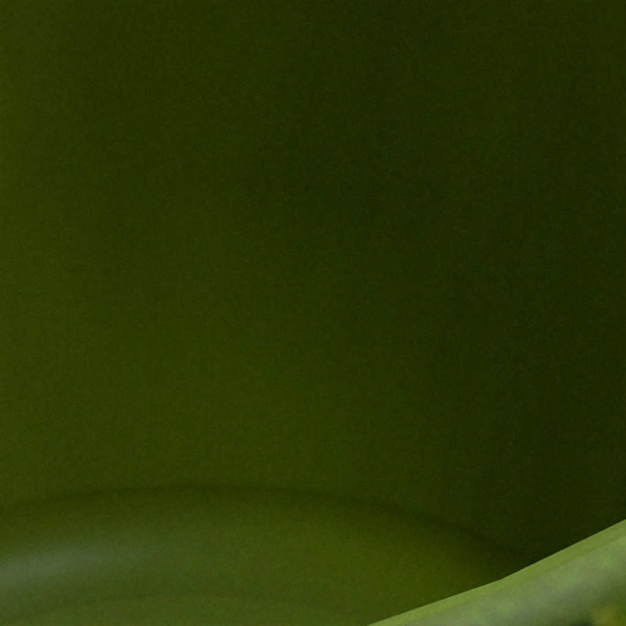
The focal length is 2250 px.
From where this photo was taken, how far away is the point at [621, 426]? Depth: 0.401 m.
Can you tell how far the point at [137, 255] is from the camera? The camera is 0.447 m from the point at [137, 255].
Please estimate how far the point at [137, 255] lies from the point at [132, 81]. Roughly 0.035 m in a straight line.
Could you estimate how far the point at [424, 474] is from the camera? Roughly 0.437 m.
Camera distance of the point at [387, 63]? About 0.431 m from the camera.
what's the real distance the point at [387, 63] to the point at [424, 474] That's roughly 0.080 m.
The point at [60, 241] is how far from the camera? About 0.444 m.
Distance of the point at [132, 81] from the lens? Maybe 0.441 m.
